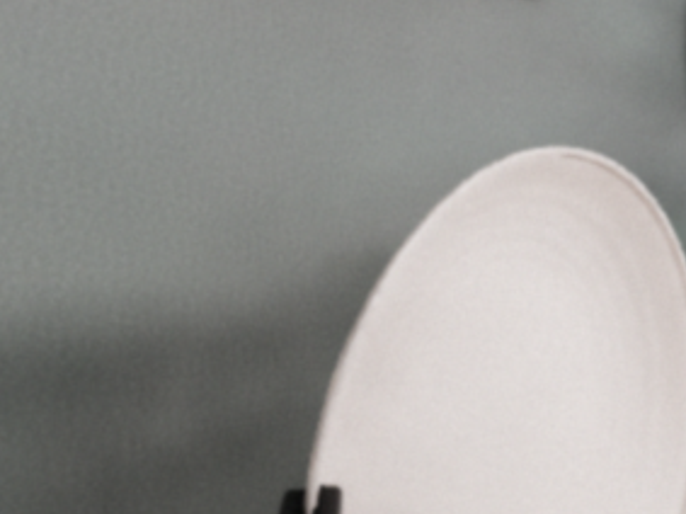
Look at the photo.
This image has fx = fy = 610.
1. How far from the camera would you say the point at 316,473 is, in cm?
14.5 centimetres.
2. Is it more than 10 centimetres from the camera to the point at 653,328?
Yes.
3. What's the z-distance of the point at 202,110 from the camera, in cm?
33.0 centimetres.
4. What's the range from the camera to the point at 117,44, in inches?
11.9 inches.
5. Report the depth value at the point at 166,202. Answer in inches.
12.7 inches.
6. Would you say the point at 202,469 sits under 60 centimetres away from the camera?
Yes.
